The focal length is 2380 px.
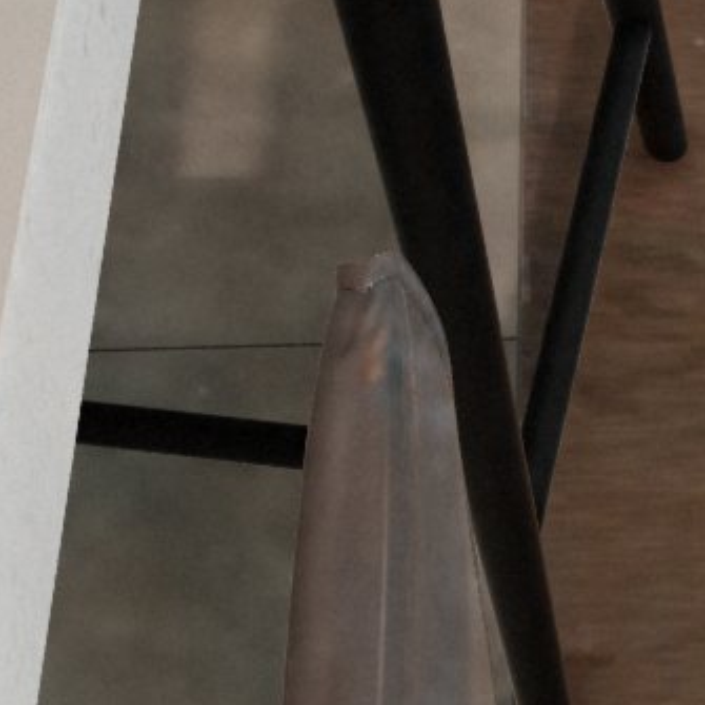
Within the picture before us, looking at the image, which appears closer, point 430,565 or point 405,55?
point 430,565

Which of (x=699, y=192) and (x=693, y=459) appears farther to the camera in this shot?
(x=699, y=192)

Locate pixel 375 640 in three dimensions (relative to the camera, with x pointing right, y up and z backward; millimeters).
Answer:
(3, -42, -346)

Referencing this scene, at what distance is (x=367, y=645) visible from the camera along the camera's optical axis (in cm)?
34.5

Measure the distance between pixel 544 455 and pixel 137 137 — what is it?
44.9cm

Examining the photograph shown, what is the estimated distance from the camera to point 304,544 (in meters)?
0.361

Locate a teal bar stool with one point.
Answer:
(510, 489)

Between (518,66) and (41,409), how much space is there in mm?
1202

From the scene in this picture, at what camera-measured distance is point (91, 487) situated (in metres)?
1.340

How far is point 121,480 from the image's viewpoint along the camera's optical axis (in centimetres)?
134.1

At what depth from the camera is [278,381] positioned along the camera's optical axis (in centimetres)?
137.1

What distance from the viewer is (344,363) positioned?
1.243ft

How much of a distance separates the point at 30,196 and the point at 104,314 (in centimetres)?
109.9

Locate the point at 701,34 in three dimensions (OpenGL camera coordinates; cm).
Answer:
(21.9, 19.9, -150.5)

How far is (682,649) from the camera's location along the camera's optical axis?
1239mm

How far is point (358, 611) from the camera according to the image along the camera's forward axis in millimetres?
349

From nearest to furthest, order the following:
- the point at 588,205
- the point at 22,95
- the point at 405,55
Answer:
the point at 22,95 < the point at 405,55 < the point at 588,205
